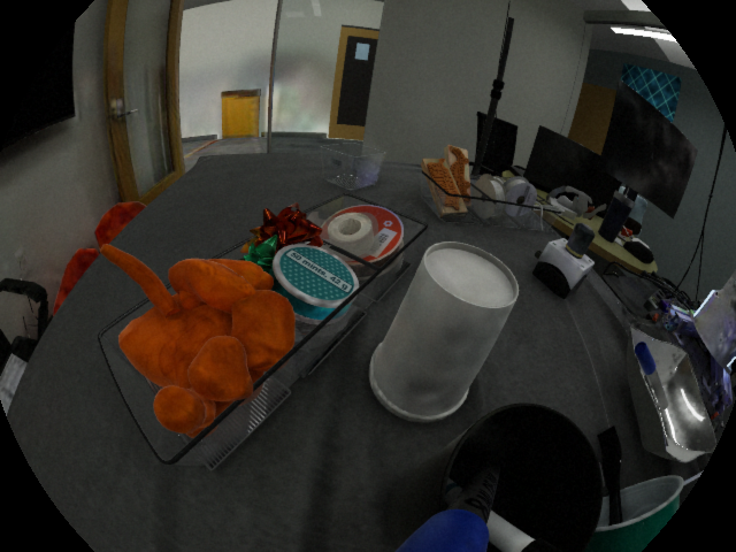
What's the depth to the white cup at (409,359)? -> 6.2 in.
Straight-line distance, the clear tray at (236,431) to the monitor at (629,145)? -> 51.9 in.
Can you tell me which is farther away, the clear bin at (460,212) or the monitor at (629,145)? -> The monitor.
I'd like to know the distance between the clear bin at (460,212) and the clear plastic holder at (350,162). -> 8.6 in.
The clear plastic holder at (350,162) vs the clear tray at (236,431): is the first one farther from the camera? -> Yes.
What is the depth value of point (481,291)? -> 5.4 in.
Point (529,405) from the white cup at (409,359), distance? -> 3.1 in.
